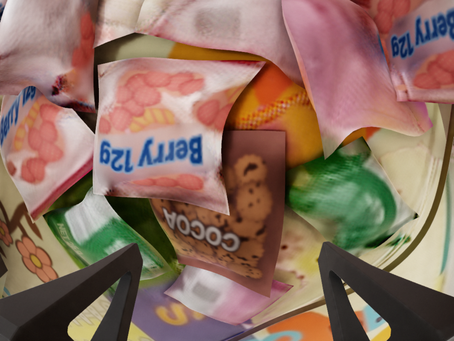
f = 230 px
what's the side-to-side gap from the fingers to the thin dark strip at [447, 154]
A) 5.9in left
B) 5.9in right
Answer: B
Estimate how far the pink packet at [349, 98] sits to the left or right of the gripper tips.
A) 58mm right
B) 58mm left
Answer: A
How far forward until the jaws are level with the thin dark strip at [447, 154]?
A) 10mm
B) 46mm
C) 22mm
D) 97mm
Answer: C
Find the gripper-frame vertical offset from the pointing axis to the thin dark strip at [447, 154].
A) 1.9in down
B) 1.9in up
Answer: B
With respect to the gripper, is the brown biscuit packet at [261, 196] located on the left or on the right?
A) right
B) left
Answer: A
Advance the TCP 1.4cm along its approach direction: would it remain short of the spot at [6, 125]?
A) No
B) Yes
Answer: B
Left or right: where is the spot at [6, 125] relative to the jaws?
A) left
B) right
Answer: A
